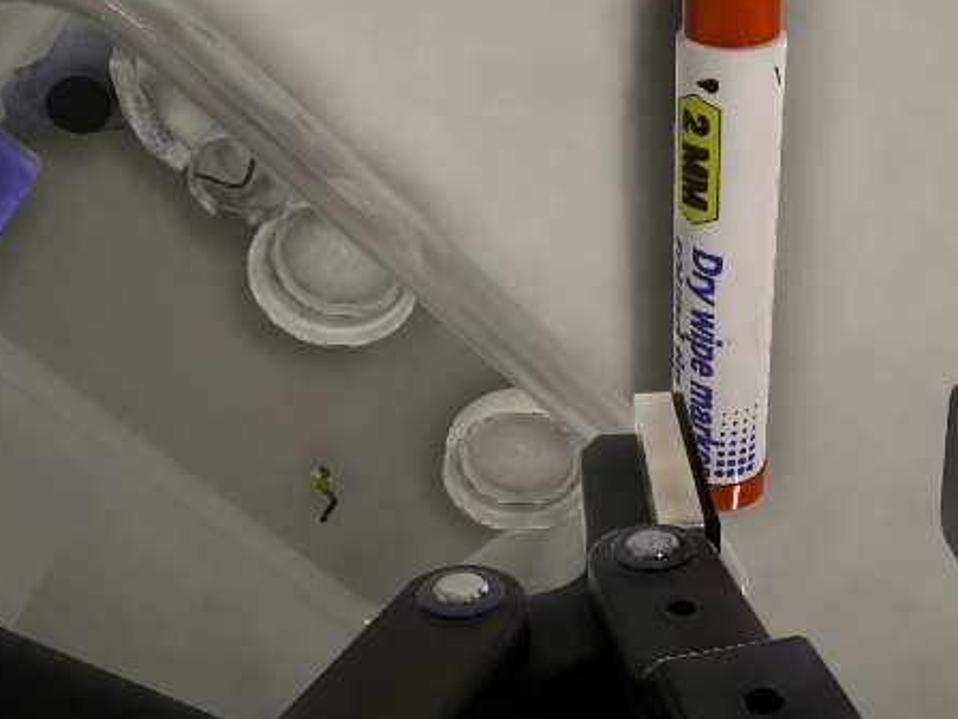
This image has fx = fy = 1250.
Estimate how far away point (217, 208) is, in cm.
22.7
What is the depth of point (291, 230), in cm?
23.9
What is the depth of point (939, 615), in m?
0.295
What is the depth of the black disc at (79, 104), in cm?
21.2
